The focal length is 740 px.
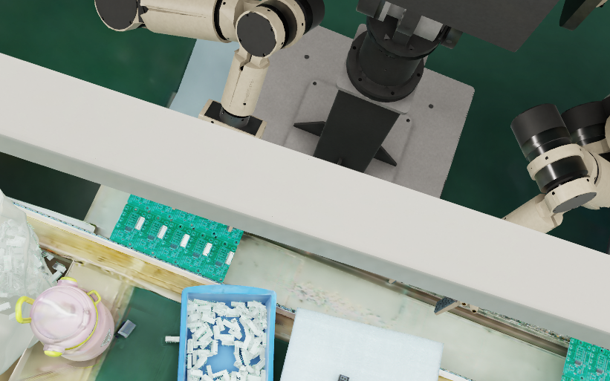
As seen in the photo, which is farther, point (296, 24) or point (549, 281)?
point (296, 24)

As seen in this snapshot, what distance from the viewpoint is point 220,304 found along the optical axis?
1090 millimetres

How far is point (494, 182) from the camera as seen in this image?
2048 millimetres

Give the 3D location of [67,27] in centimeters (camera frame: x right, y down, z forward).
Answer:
(-64.2, -44.3, 202.5)

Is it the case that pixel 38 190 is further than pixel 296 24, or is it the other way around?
pixel 38 190

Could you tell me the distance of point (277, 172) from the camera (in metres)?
0.428

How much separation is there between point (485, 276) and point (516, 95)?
1.815 meters

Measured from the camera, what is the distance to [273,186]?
0.426m

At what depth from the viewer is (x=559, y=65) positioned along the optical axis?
218.5 centimetres

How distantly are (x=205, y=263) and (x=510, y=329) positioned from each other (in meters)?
0.525

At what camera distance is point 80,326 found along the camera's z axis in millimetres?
936

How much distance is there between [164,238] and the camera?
44.97 inches

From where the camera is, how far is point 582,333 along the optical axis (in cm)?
44.2

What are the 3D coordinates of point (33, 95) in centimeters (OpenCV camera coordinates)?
(-15.4, -5.4, 42.4)

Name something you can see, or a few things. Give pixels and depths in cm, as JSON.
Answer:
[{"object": "green circuit board", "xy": [194, 261], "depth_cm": 113.7}, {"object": "white foam sheet", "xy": [373, 379], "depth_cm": 103.5}]

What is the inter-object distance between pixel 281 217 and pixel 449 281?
0.336 ft

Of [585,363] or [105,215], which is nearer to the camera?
[585,363]

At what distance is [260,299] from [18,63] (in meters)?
0.716
